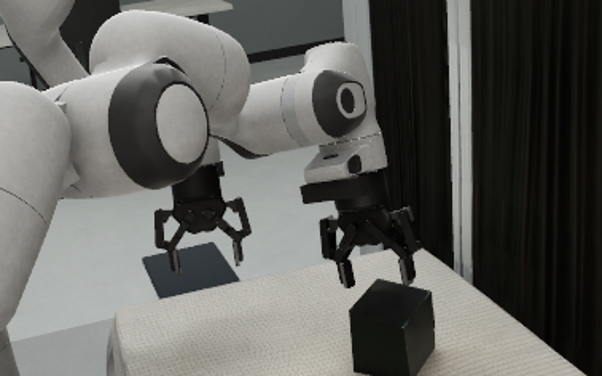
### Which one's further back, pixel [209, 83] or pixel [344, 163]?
My answer is pixel [344, 163].

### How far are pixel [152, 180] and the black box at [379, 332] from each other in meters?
I'd say 0.559 m.

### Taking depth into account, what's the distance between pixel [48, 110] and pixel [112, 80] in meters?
About 0.074 m apart.

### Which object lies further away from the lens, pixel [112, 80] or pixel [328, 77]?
It's pixel [328, 77].

